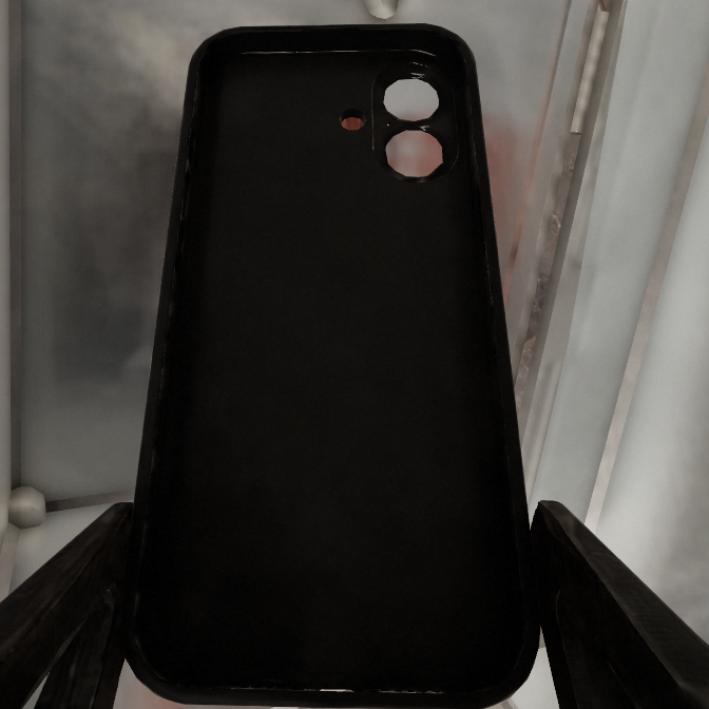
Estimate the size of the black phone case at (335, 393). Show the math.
Physical span ≈ 15.8 cm
Edges: (328, 707), (344, 24)
Apparent span = √((344 − 328)² + (707 − 24)²) = 683 px
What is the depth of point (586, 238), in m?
0.14
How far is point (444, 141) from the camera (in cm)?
13.0
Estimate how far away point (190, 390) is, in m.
0.11
